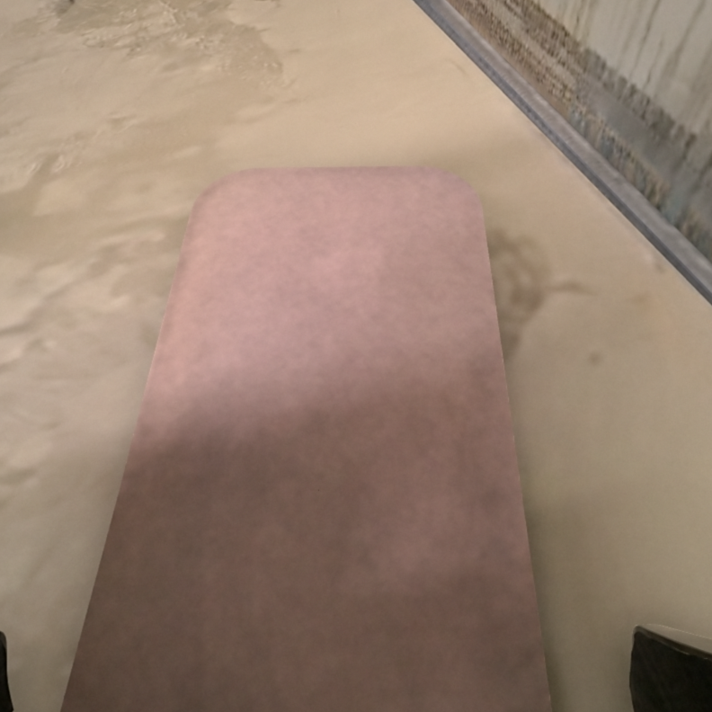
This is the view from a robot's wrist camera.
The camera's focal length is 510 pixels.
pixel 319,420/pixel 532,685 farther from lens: pixel 319,420
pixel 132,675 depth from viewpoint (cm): 7.1
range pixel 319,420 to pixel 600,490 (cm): 6.9
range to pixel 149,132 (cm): 19.3
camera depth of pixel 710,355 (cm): 12.8
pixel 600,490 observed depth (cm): 11.1
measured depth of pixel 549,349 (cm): 13.2
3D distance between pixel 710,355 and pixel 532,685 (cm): 10.4
